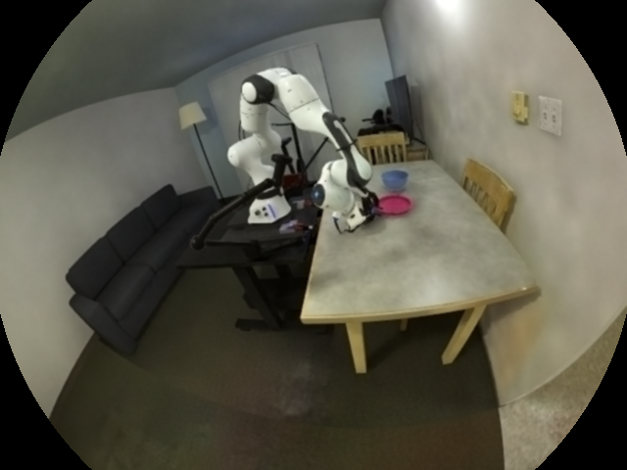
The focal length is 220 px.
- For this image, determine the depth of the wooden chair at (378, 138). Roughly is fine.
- 1.78 m
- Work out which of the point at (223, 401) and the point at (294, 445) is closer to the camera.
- the point at (294, 445)
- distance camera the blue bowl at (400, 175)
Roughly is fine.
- 1.14 m
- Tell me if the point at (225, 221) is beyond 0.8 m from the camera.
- yes
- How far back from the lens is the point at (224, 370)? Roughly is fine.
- 1.21 m
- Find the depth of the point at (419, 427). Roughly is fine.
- 0.71 m
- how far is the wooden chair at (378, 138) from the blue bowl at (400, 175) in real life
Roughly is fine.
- 0.84 m
